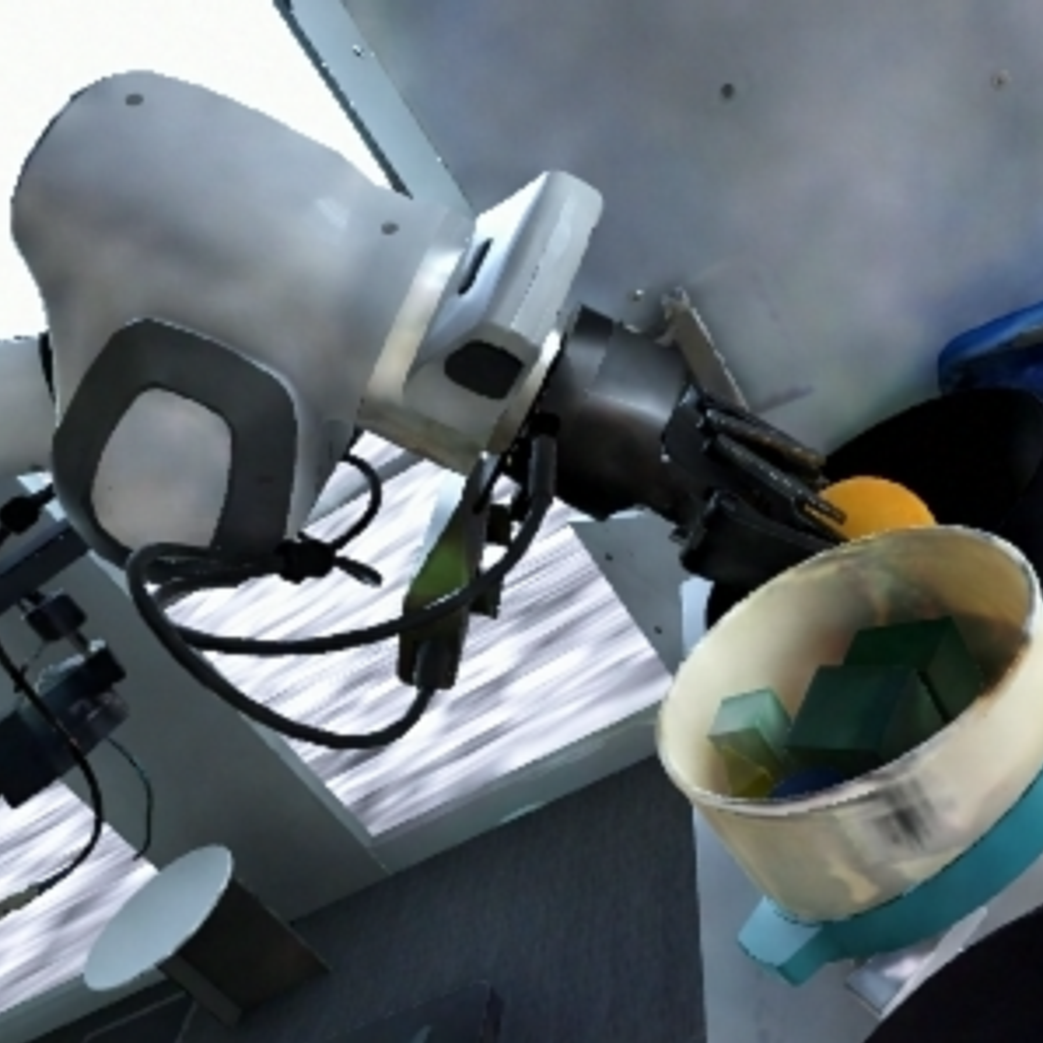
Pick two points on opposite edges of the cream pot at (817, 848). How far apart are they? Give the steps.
Physical size ≈ 12.1 cm
Opposite edges: (717, 832), (1036, 581)
Size in pixels = √((1036 − 717)² + (832 − 581)²) = 406 px
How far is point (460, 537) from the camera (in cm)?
41.5
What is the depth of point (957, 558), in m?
0.361
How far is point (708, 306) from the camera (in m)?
0.551
